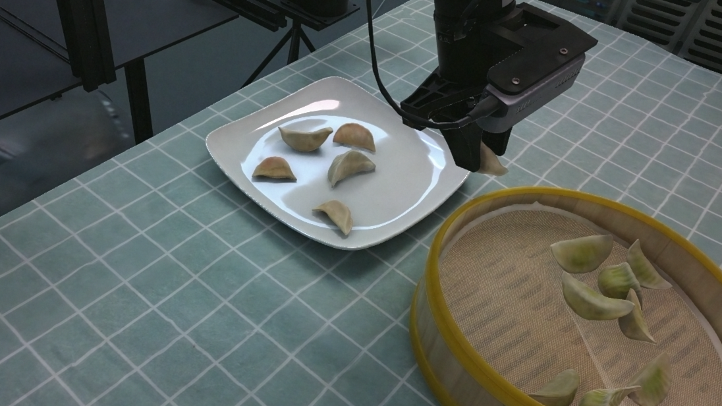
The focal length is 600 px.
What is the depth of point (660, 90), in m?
0.843
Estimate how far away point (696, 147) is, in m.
0.752
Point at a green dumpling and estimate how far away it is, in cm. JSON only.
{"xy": [653, 390], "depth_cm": 44.9}
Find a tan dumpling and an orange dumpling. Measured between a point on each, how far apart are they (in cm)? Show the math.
Tan dumpling: at (339, 212), depth ≈ 58.6 cm
Orange dumpling: at (364, 140), depth ≈ 67.5 cm
Offset in the image plane ≈ 9.1 cm
Depth offset = 67.5 − 58.6 = 8.9 cm
Straight-line distance = √(offset in the image plane² + depth offset²) = √(9.1² + 8.9²) = 12.7 cm
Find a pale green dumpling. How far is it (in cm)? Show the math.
Pixel: (646, 275)
Edges: (629, 248), (659, 289)
Size in pixels = √((659 − 629)² + (289 − 248)²) = 51 px
Physical size ≈ 4.3 cm
Distance from the camera = focal length × physical size ÷ size in pixels = 600 × 4.3 ÷ 51 = 50.6 cm
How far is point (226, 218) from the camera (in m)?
0.592
